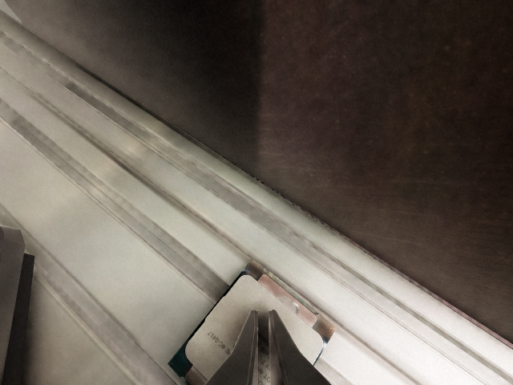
pixel 24,66 offset left or right of the gripper: 16.6 centimetres left
offset to pixel 78,25, gripper frame: 9.2 centimetres left / 13.7 centimetres up / 2.3 centimetres forward
wrist-cam gripper alignment to pixel 137,364: 5.5 centimetres left / 2.3 centimetres down
